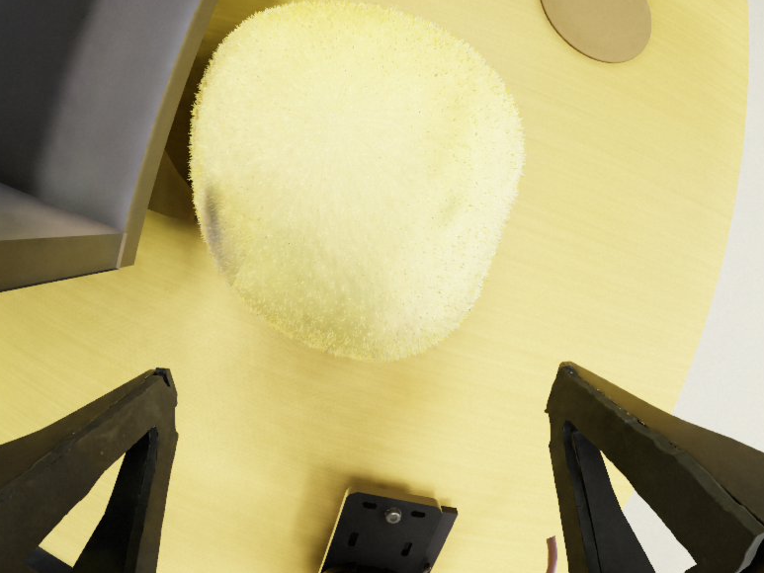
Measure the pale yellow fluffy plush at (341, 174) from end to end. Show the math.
Physical span ≈ 16.1 cm
Endpoints: (190, 122), (505, 230)
Apparent span = √((505 - 190)² + (230 - 122)²) = 333 px
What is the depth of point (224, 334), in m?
0.302
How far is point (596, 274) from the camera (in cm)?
28.8
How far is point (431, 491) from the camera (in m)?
0.297
